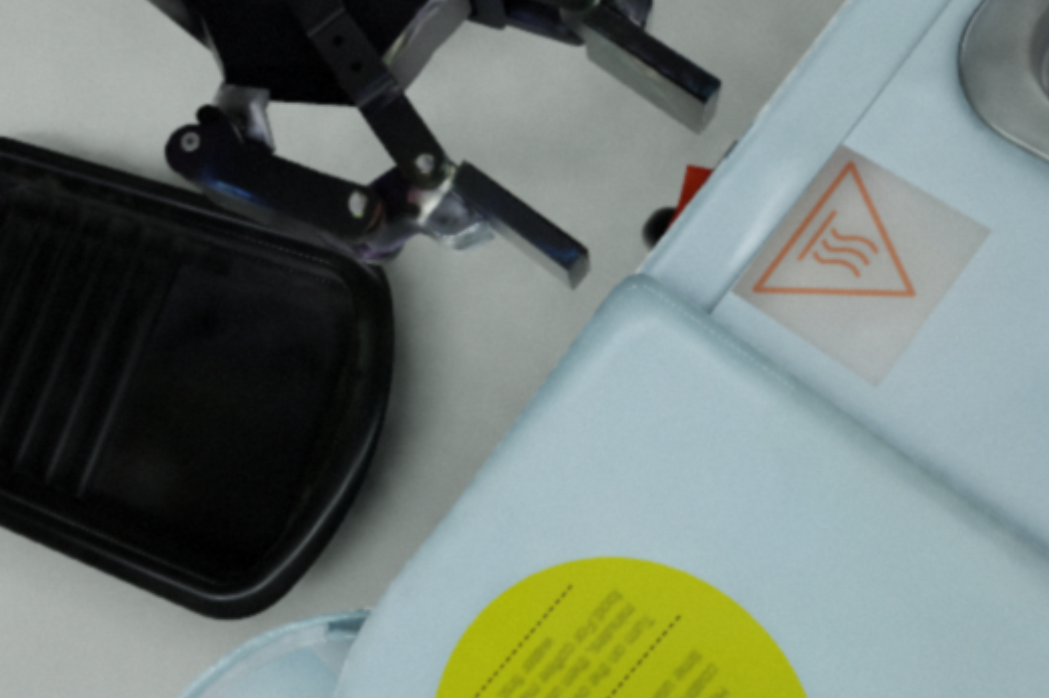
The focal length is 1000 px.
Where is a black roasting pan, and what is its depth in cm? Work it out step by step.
Position in the image: (117, 433)
Endpoints: (44, 547), (189, 190)
Size in the image = √((189 − 44)² + (547 − 190)²) = 385 px
True size ≈ 15.4 cm
Depth = focal length × true size / size in the image = 1000 × 15.4 / 385 = 40.0 cm
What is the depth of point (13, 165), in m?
0.44
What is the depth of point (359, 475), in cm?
37.5
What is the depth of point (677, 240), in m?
0.19
